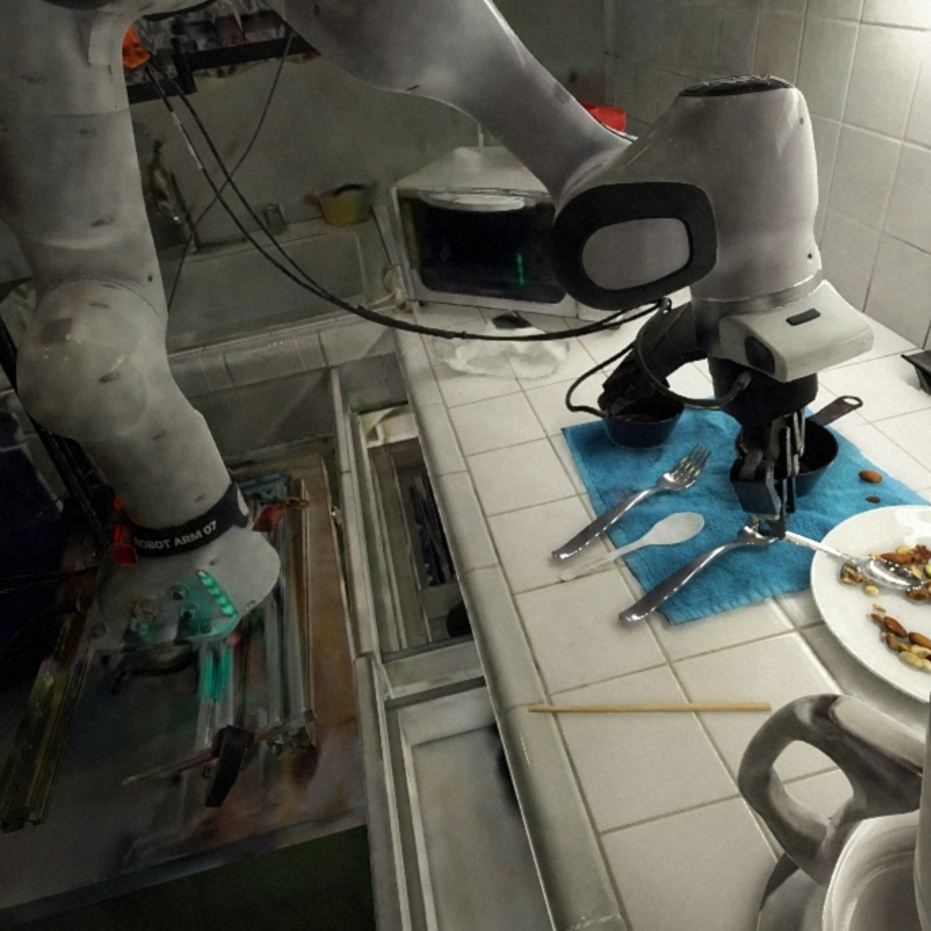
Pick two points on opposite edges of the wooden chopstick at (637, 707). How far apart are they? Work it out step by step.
Real size ≈ 18.1 cm
Edge pixels: (528, 707), (770, 707)
Size in pixels = 770 − 528 = 242 px
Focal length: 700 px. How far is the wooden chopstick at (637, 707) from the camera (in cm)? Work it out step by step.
Distance = focal length × real size / size in pixels = 700 × 18.1 / 242 = 52.4 cm
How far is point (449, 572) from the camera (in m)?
0.888
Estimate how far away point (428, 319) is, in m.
1.127
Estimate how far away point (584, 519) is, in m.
0.711
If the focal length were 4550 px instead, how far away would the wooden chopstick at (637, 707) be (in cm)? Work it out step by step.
Distance = focal length × real size / size in pixels = 4550 × 18.1 / 242 = 340.3 cm
